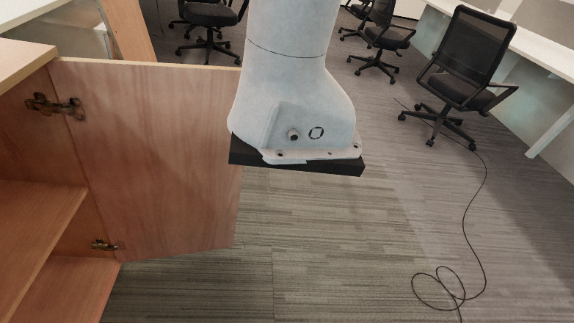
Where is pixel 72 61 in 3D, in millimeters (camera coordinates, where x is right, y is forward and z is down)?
(-445, 558, -208)

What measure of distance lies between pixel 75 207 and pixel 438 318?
1430 millimetres

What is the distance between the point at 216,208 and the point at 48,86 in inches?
23.77

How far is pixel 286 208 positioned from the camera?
1.51 meters

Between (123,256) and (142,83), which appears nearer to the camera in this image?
(142,83)

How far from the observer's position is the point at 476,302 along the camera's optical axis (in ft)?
4.38

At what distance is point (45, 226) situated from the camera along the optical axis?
683 millimetres

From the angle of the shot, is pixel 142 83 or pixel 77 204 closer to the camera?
pixel 142 83

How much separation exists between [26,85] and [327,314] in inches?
47.58

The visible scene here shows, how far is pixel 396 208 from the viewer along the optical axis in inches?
66.22

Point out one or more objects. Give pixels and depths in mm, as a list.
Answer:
- wooden panel (118, 3): 1392 mm
- cabinet door (155, 196): 883 mm

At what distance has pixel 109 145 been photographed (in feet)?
2.34

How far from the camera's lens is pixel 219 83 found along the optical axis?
686 millimetres

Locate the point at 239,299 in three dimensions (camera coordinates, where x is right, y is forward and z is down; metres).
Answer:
(-0.190, 1.117, 0.549)

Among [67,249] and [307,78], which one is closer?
[307,78]

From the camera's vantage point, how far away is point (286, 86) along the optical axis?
1.171 feet

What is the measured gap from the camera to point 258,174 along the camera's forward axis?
166.0 centimetres

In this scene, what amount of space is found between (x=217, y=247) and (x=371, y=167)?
3.883ft
